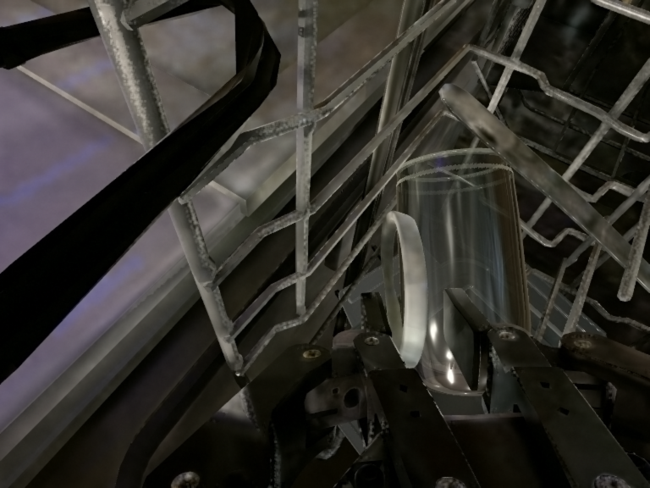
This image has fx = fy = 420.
**Question:** How far is the spot at (x=640, y=29) to the ring seen at (x=418, y=287), in inches?
**Answer:** 22.7

**Question:** How much farther into the scene does the ring seen at (x=418, y=287) lie than the spot at (x=495, y=436), in inches?
**Answer:** 4.0

**Question:** what is distance between the spot at (x=371, y=374) and the dish seen at (x=519, y=152)
In inches, please.
**Answer:** 5.3

**Question:** Which object has the greater depth, the spot at (x=398, y=383) or the spot at (x=640, y=29)?
**Answer:** spot at (x=640, y=29)

**Question:** depth from camera for the dish seen at (x=519, y=152)
In inches, please.
**Answer:** 7.2

**Question:** What's the spatial distance between the spot at (x=495, y=436) and the spot at (x=322, y=391), in inches?
**Answer:** 1.8

